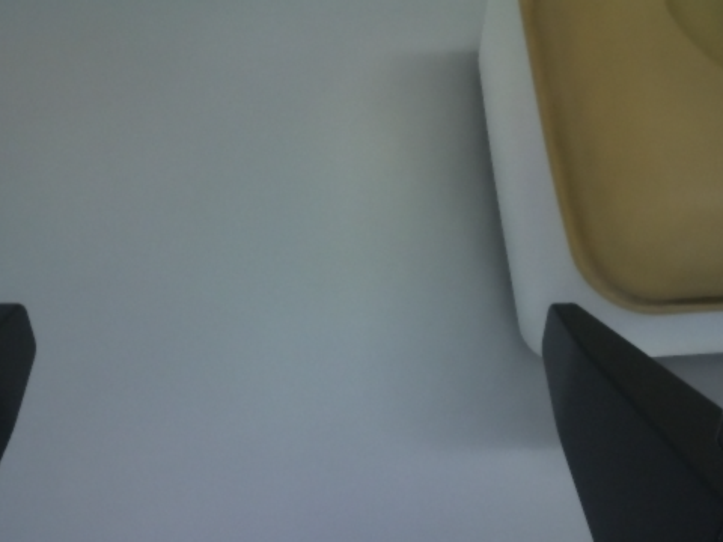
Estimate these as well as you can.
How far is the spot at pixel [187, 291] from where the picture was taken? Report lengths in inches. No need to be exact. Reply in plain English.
The spot at pixel [187, 291] sits about 17 inches away.
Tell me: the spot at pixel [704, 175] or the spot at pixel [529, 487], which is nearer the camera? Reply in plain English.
It's the spot at pixel [704, 175].
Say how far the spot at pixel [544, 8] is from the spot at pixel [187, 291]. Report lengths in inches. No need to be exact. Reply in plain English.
They're about 10 inches apart.
